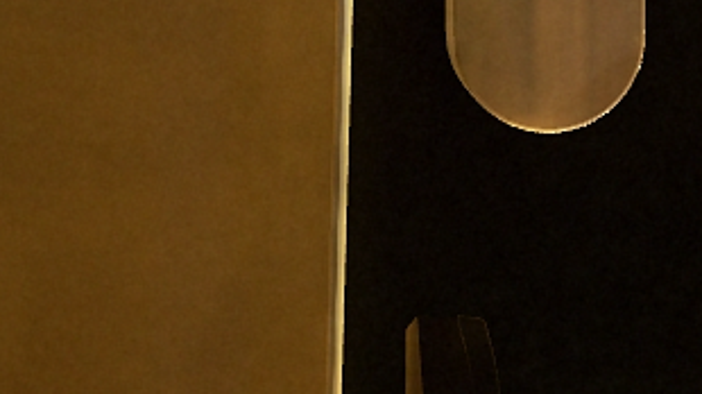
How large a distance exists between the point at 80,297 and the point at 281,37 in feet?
0.140

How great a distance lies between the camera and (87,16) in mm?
217

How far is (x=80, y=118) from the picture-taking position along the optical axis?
21.8 centimetres

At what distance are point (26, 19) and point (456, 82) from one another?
60 mm

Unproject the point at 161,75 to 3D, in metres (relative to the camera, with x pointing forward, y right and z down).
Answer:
(0.218, -0.024, -0.015)

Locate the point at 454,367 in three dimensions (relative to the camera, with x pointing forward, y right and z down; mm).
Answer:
(154, 9, 15)

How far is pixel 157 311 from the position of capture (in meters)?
0.222

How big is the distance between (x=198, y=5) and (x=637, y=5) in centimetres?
5.6

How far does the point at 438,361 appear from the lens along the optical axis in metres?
0.155

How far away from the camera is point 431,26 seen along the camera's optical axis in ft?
0.773

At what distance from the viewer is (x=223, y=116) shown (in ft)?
0.717

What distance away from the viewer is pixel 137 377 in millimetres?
223

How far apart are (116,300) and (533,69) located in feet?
0.202

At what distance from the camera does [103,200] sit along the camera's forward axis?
0.220 m

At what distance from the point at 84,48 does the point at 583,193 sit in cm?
7.2

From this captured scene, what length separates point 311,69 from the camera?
0.714 feet

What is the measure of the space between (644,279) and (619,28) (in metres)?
0.042

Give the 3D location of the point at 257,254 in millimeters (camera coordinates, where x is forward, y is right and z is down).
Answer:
(221, -12, 7)
